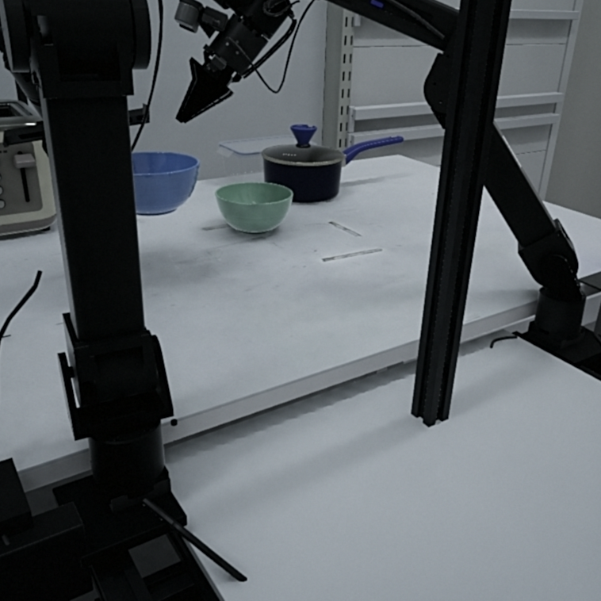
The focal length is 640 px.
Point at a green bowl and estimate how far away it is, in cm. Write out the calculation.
Location: (273, 199)
Edge pixels: (219, 208), (289, 208)
Apparent span = 289 − 219 = 70 px
Real span ≈ 11.5 cm
Distance from the camera = focal length × real span / apparent span = 640 × 11.5 / 70 = 105.1 cm
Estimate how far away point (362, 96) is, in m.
1.993
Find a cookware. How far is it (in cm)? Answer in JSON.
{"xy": [303, 151], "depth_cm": 123.1}
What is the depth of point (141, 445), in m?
0.527
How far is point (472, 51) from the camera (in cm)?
53.7
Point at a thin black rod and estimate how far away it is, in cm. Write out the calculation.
Location: (191, 537)
Edge pixels: (143, 500), (244, 581)
Apparent span = √((244 − 143)² + (581 − 500)²) = 129 px
Real span ≈ 10.2 cm
Distance from the camera = focal length × real span / apparent span = 640 × 10.2 / 129 = 50.6 cm
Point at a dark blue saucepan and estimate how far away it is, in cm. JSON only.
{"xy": [318, 181], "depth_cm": 121.8}
